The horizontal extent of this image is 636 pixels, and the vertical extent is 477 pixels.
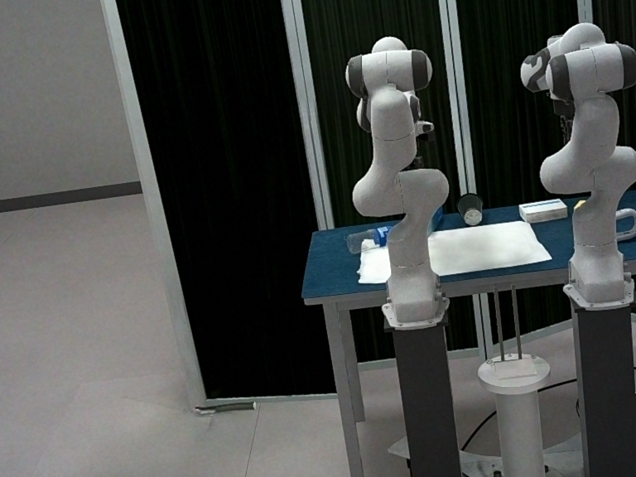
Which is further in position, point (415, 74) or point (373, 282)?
point (373, 282)

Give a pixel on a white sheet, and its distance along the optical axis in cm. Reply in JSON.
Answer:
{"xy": [462, 259], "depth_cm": 323.4}

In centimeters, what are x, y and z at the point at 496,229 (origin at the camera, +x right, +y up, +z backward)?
(57.9, 2.8, -344.6)

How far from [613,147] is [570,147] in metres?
0.109

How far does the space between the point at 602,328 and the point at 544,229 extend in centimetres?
59.1

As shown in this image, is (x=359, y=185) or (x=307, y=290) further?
(x=307, y=290)

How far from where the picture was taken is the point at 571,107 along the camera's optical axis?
303.3 centimetres

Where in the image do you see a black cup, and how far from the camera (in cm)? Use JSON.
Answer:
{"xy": [471, 209], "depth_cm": 350.3}

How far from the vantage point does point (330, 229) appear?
12.164 feet

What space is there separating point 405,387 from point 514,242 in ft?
2.097

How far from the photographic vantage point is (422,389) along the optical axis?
297.2cm

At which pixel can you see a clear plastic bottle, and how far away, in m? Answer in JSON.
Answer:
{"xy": [367, 239], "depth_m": 3.411}

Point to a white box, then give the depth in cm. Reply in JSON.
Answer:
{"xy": [549, 213], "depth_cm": 345.3}

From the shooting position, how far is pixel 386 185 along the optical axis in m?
2.775

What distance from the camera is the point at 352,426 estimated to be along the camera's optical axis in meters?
3.335

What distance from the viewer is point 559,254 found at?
3.171 m

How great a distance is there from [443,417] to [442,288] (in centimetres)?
38.0

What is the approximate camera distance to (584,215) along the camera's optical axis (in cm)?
279.2

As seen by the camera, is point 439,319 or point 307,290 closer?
point 439,319

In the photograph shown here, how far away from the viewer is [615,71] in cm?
250.4

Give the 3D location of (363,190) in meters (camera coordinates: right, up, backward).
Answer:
(0.119, 0.128, -2.813)
